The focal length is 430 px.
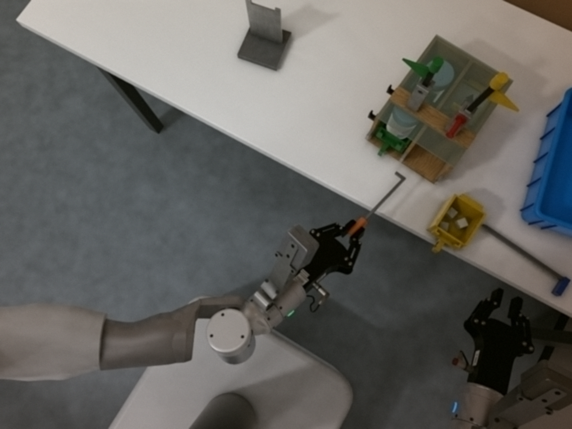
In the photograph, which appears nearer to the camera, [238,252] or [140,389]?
[140,389]

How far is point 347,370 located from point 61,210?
1044mm

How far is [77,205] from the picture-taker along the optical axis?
4.615 feet

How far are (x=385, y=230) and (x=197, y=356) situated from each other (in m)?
0.687

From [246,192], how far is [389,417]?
0.806m

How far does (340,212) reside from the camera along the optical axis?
1.381 m

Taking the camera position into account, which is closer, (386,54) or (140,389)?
(386,54)

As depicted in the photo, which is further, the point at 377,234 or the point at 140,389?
the point at 377,234

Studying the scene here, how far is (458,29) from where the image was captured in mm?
825

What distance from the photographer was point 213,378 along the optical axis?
41.05 inches

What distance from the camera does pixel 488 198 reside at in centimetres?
75.8

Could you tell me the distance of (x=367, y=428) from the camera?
4.105 feet

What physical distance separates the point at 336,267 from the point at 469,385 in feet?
0.777

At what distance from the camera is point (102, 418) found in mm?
1274

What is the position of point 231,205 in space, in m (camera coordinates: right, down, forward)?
(-0.178, -0.028, 1.394)

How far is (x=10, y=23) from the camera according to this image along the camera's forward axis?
154.9cm

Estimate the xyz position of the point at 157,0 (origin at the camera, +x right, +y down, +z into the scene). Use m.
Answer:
(-0.256, -0.426, 0.854)
